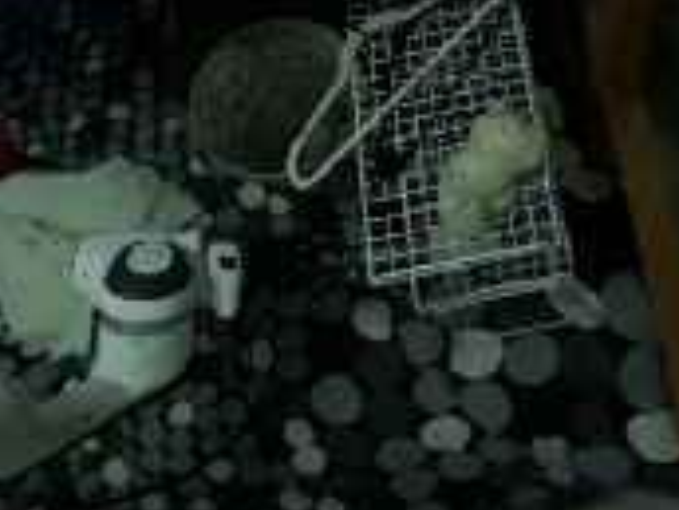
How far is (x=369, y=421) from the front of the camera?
123.8 centimetres

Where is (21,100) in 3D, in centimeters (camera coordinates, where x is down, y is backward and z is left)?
(-32.9, -161.6, 58.4)

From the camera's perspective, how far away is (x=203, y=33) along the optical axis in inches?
56.71

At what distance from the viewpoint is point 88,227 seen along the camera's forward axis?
55.54 inches

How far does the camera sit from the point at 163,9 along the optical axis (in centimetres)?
160.5

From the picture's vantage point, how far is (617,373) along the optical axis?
1.088m

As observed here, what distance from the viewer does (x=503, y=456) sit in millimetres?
1225

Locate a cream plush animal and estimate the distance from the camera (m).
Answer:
(467, 211), 0.829 m

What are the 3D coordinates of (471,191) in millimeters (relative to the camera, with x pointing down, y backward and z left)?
(-79, -833, -167)

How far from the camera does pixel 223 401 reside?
4.314ft

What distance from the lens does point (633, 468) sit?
3.927ft
